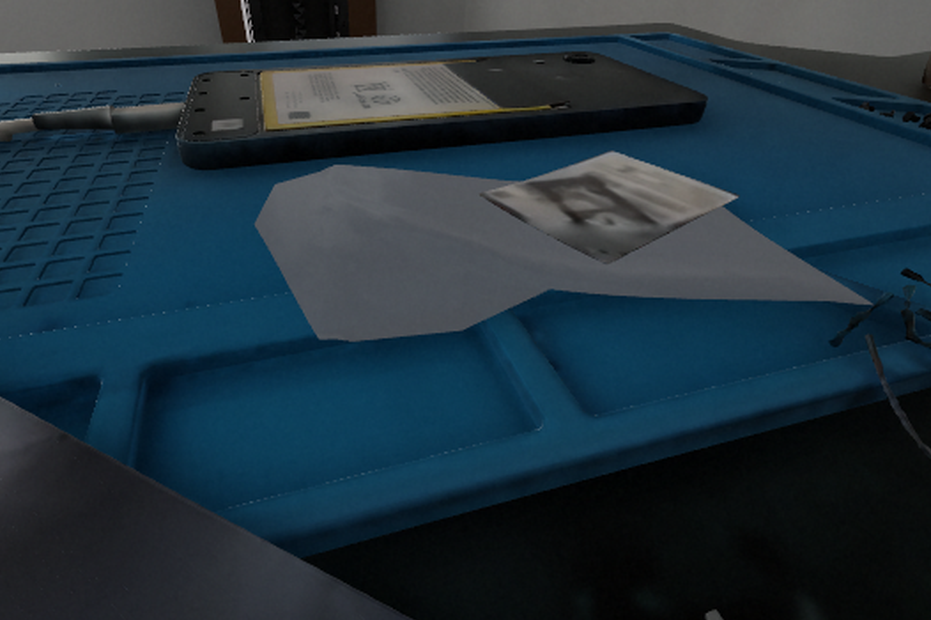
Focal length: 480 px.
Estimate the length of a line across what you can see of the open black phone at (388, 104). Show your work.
True size ~ 19.0 cm
Endpoints: (113, 130), (665, 78)
Apparent size = sqrt((665 - 113)**2 + (130 - 78)**2) = 554 px
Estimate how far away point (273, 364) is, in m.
0.074
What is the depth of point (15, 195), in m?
0.118
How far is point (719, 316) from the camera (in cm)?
8.4
